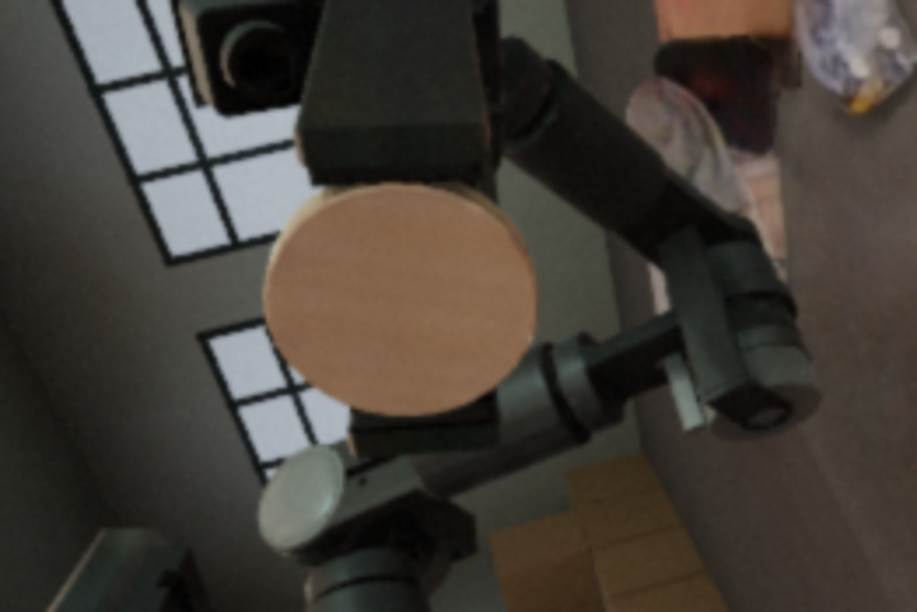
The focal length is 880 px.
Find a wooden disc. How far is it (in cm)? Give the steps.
Position in the image: (372, 333)
Edge pixels: (263, 297), (538, 297)
Size in the image = 538 - 263 = 275 px
True size ~ 3.4 cm
Depth = focal length * true size / size in the image = 880 * 3.4 / 275 = 10.9 cm
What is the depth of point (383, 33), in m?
0.12
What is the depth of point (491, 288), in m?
0.11
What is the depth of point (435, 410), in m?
0.12
